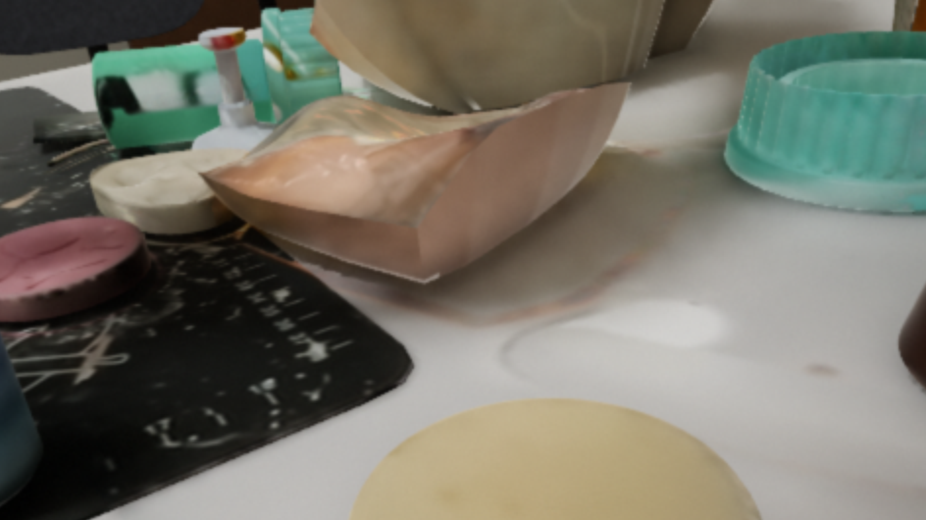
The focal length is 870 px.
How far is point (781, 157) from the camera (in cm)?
26.8
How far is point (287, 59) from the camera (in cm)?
33.1
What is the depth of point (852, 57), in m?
0.31
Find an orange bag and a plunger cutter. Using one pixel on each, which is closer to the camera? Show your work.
Orange bag: at (393, 222), depth ≈ 21.8 cm
Plunger cutter: at (244, 122), depth ≈ 32.7 cm
Depths: 21.8 < 32.7
Closer to the camera: orange bag
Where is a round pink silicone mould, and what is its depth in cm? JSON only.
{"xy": [73, 263], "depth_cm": 25.1}
